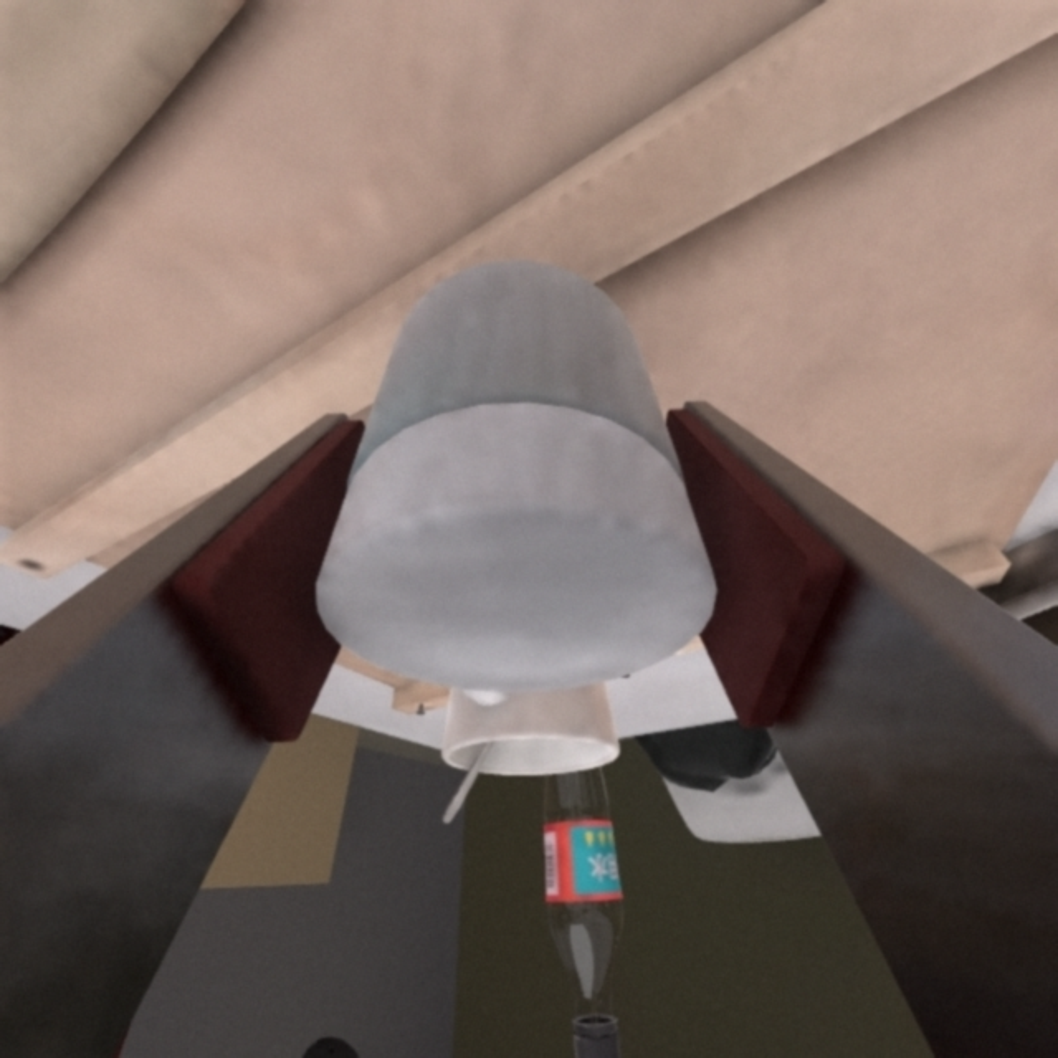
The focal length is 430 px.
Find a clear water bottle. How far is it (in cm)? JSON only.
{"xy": [574, 926], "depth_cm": 31.2}
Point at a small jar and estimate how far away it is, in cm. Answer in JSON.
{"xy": [561, 318], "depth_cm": 5.8}
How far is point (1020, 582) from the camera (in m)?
0.243
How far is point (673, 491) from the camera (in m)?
0.047
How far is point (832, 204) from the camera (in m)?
0.117
